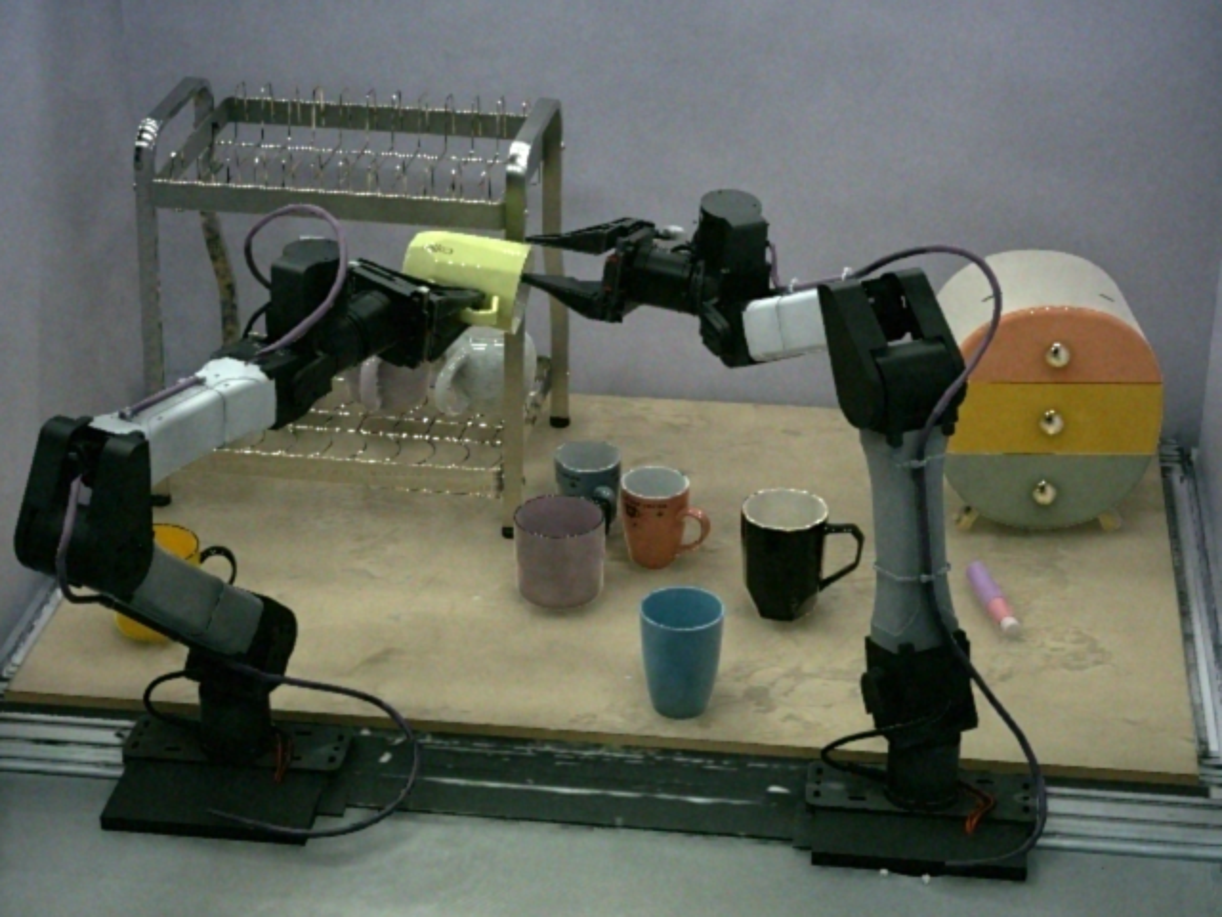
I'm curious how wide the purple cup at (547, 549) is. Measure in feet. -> Approximately 0.3 feet
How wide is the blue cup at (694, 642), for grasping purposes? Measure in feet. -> Approximately 0.2 feet
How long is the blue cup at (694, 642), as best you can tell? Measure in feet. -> Approximately 0.4 feet
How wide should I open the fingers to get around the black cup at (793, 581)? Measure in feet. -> Approximately 0.4 feet
